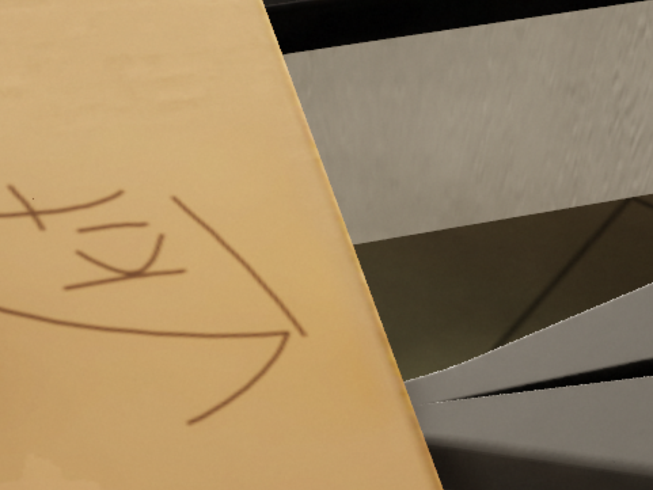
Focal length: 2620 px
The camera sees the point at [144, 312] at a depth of three hundred eighty-nine millimetres.
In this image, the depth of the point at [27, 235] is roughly four hundred one millimetres.
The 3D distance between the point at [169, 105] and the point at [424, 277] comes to one thousand three hundred thirty-six millimetres.
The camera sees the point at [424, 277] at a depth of one thousand seven hundred sixty-one millimetres.
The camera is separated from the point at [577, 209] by one thousand eight hundred fifteen millimetres.
